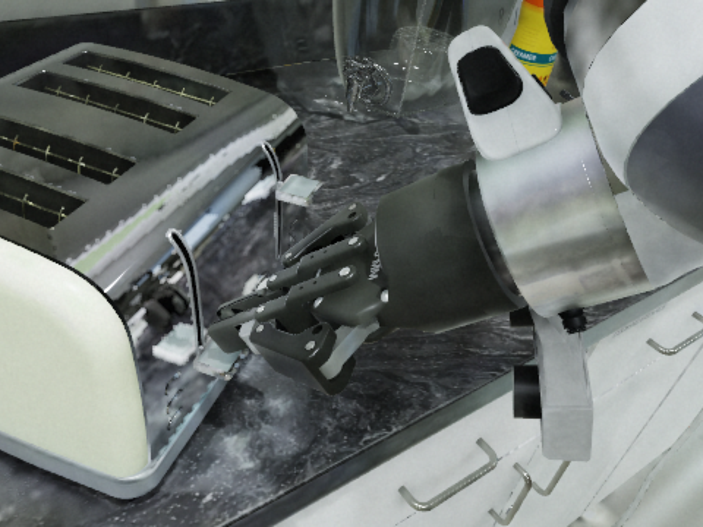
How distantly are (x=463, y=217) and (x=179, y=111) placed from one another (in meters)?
0.250

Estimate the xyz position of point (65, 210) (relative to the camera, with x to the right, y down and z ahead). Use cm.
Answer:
(-16.3, -3.0, 35.4)

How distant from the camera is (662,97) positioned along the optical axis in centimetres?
15.8

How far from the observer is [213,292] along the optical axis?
39.5 cm

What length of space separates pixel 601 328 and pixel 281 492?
36.2 cm

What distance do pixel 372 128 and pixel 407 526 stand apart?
48.6 cm

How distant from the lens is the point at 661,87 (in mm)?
158

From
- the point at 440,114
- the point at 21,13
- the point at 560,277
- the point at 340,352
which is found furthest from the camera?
the point at 440,114

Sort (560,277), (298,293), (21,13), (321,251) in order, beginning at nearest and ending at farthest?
(560,277)
(298,293)
(321,251)
(21,13)

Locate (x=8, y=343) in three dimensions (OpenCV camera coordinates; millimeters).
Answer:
(-185, 43, 332)

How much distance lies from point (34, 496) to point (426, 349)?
0.313m

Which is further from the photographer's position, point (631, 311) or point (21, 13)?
point (21, 13)

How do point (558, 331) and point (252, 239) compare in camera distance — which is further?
point (252, 239)

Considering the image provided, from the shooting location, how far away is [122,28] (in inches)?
30.59

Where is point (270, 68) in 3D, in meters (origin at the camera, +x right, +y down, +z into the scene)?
(-0.123, -0.294, 0.955)

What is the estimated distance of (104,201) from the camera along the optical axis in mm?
345

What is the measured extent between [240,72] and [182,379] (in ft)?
2.126

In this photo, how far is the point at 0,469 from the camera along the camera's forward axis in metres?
0.398

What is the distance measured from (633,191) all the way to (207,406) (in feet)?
1.093

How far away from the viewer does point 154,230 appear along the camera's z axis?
0.342 metres

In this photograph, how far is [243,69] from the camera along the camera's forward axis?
3.021 feet

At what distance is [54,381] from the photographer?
33.9 cm

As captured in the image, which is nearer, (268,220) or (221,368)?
(221,368)
